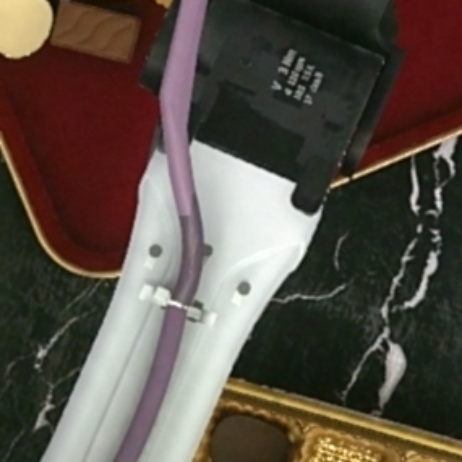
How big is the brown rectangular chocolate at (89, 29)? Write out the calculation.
Actual span: about 3.5 cm
Opposite edges: (55, 21), (135, 41)
Span in the image = sqrt((135 - 55)^2 + (41 - 21)^2) = 82 px
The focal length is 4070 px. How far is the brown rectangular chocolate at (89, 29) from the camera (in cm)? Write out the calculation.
Distance = focal length * actual span / span in the image = 4070 * 3.5 / 82 = 173.7 cm
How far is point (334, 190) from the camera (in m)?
1.741
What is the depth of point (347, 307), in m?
1.738
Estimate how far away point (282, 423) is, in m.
1.721
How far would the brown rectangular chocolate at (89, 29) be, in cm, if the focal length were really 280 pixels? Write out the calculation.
Distance = focal length * actual span / span in the image = 280 * 3.5 / 82 = 12.0 cm
